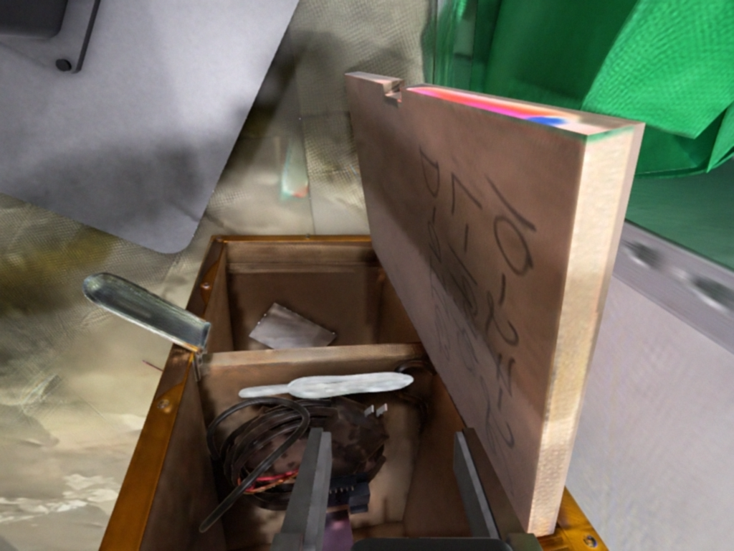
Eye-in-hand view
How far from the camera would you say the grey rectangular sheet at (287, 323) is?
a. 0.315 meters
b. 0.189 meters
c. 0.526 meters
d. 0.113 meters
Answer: c
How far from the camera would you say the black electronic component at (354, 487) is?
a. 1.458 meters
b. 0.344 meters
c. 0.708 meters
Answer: b
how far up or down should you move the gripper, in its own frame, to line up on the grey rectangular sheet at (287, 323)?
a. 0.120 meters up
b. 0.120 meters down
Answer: b
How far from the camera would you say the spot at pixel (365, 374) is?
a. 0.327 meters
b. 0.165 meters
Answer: a
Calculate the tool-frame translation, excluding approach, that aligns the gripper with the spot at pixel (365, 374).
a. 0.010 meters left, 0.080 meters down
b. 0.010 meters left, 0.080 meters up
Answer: a
